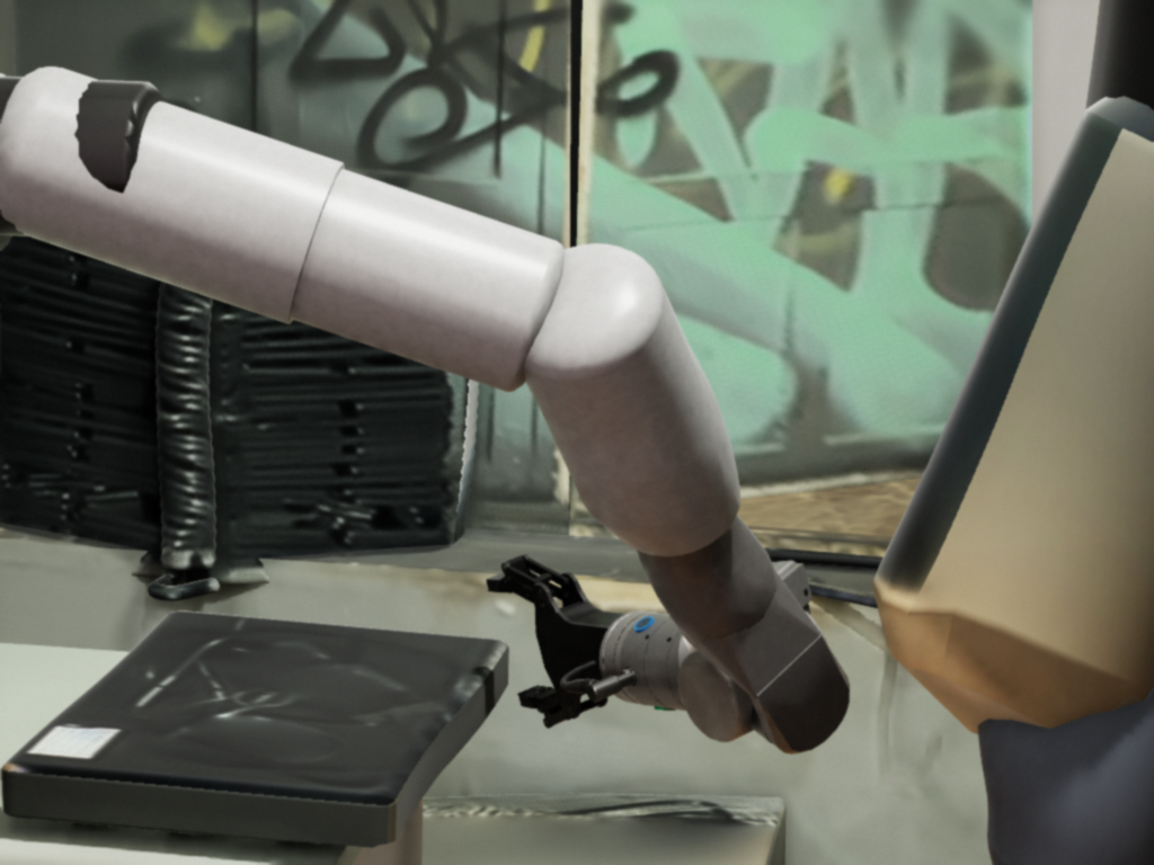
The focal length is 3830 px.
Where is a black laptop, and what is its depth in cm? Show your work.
Pixel: (305, 774)
Endpoints: (63, 711), (463, 747)
Size in pixels = √((463 - 63)² + (747 - 711)²) = 402 px
Physical size ≈ 25.3 cm
Depth = focal length · physical size / size in pixels = 3830 · 25.3 / 402 = 241.0 cm
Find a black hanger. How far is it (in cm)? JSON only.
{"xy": [781, 554], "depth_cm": 334.7}
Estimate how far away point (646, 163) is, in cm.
336.9
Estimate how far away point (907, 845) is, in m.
3.321
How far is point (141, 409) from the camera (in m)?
3.329
